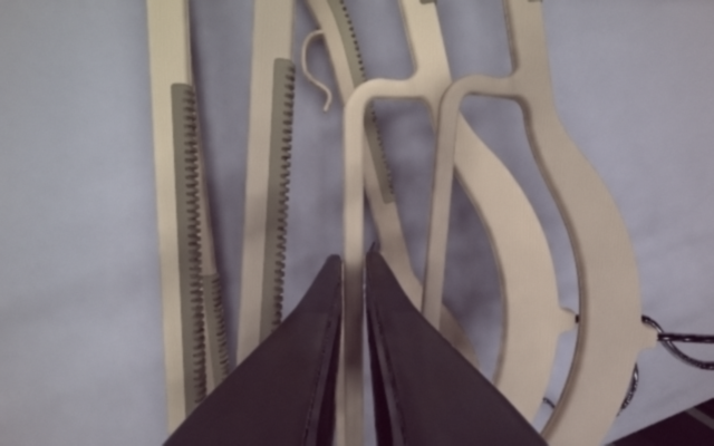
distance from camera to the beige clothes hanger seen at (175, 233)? ~0.091 m
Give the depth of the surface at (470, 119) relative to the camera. ~0.129 m
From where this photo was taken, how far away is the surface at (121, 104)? ~0.113 m
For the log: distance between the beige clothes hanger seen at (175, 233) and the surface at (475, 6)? ~0.142 m
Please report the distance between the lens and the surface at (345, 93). ~0.116 m
